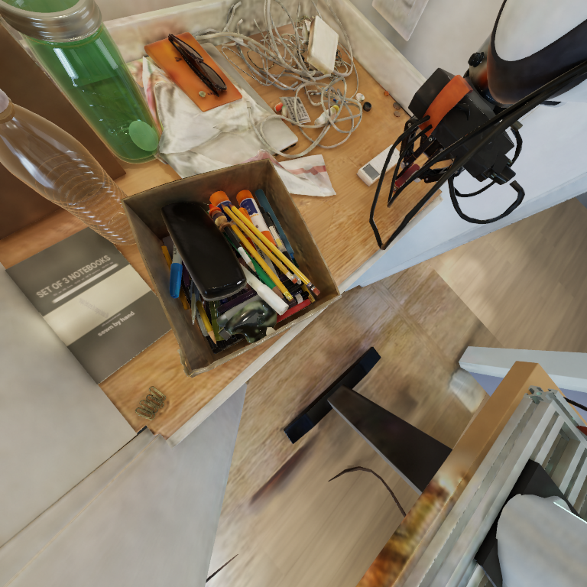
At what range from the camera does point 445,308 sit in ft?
4.202

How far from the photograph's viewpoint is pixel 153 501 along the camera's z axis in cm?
20.0

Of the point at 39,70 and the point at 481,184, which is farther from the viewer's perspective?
the point at 481,184

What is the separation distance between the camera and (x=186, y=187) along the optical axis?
24.6 cm

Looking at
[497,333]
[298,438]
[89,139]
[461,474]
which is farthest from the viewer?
[497,333]

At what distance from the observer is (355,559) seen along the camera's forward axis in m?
0.887

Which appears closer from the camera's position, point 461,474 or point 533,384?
point 461,474

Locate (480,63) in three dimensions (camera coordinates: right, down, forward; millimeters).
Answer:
(220, -271, 220)

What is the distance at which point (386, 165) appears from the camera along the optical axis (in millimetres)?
257

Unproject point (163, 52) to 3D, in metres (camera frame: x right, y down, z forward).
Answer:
(-0.251, -0.464, 0.359)

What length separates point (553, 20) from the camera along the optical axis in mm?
114

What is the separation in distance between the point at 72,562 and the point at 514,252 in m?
2.439

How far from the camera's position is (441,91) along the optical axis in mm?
217

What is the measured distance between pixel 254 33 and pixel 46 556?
88.8cm

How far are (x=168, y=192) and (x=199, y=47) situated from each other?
39.9 centimetres

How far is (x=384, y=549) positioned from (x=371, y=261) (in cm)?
51.5

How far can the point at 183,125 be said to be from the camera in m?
0.341
